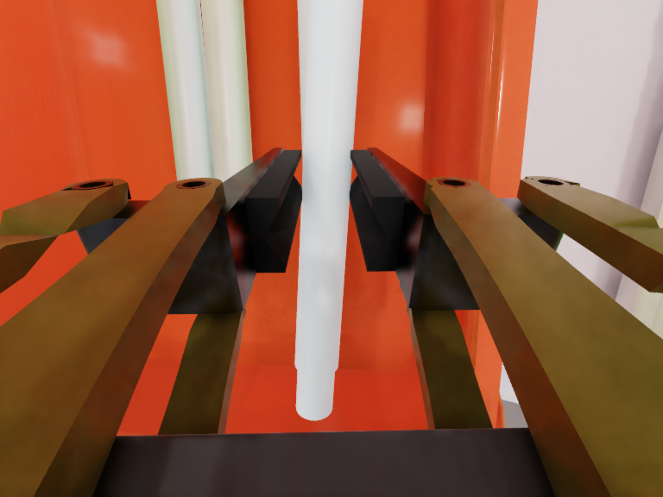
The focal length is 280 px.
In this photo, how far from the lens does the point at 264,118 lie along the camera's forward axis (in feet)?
0.627

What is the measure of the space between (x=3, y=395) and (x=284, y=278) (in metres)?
0.196

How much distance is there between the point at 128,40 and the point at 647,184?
1.376 feet

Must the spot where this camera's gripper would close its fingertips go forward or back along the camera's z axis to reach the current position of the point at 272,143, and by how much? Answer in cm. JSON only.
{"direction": "forward", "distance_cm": 6.8}

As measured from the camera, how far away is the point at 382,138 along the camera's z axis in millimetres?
184

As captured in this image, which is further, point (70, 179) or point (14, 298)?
point (70, 179)

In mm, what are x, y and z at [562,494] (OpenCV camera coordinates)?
(11, 12, 14)

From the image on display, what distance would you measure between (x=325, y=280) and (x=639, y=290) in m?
0.259

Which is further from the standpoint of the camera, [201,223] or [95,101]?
[95,101]

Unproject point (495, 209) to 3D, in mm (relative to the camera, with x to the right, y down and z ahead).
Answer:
(23, -6, 40)

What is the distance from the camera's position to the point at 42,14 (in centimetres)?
18.8

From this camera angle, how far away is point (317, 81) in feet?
0.369

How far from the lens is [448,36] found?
5.85 inches

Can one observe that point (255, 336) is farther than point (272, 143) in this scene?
Yes

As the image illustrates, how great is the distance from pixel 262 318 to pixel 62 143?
0.627ft

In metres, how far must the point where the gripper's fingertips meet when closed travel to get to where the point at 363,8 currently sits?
0.126

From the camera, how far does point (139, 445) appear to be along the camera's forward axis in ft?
0.056

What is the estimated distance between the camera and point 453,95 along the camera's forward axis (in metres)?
0.141

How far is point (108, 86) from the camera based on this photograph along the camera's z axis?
0.200 metres

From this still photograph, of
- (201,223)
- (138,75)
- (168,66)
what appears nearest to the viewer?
(201,223)

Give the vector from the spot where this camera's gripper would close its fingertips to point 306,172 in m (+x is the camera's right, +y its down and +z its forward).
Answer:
(-0.008, 0.001, -0.005)

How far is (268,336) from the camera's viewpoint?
220 millimetres

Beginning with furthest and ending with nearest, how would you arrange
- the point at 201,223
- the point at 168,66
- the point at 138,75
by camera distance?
the point at 138,75 > the point at 168,66 > the point at 201,223

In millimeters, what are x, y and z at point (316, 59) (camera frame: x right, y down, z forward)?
(-6, -76, 111)

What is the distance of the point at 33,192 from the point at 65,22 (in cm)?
12.2

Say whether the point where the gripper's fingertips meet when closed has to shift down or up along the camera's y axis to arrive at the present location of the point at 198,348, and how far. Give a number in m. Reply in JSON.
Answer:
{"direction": "down", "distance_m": 0.052}
